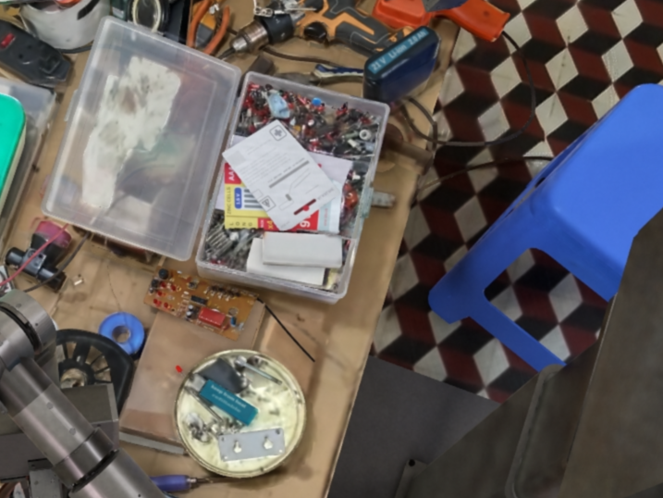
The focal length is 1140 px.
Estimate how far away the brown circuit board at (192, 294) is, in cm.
131.7
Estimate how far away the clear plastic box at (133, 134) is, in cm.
124.1
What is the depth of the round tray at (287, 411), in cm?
128.9
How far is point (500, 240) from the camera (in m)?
1.69
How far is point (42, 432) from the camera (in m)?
0.92
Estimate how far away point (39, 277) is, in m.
1.33
